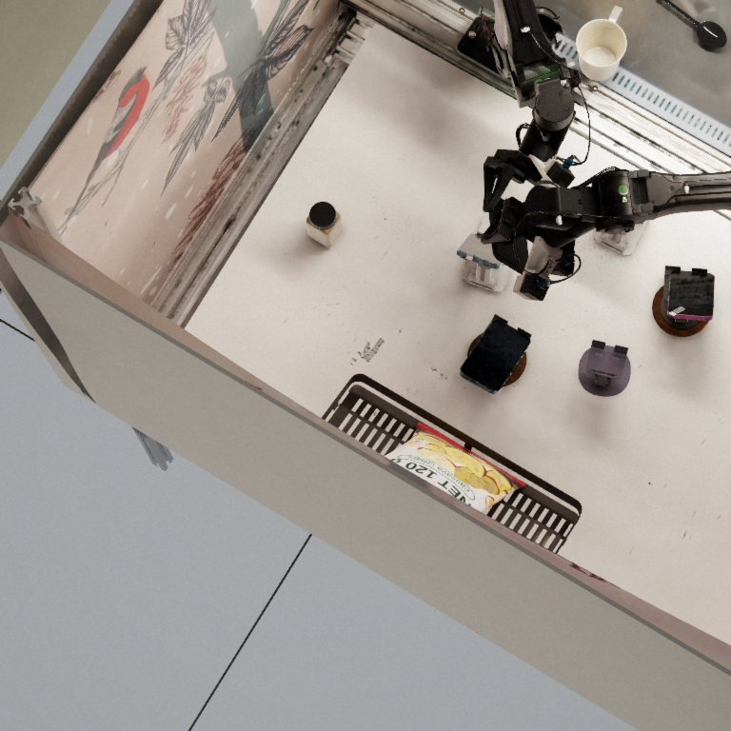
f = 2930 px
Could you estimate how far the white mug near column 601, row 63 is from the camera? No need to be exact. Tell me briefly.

Close to 4.8m.

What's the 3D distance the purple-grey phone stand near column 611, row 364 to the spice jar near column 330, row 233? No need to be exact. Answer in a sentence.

They're about 0.5m apart.

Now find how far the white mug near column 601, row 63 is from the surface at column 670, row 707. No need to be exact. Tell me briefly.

Looks like 1.2m.

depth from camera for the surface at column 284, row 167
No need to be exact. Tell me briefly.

Somewhere near 4.9m.

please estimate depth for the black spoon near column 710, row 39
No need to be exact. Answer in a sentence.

The depth is 4.8m.

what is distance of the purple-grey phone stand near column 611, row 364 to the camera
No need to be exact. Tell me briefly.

4.6m or so.

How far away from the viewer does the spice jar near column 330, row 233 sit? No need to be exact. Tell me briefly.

About 4.7m.

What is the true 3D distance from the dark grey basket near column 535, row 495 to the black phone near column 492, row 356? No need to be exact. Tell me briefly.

About 0.3m apart.

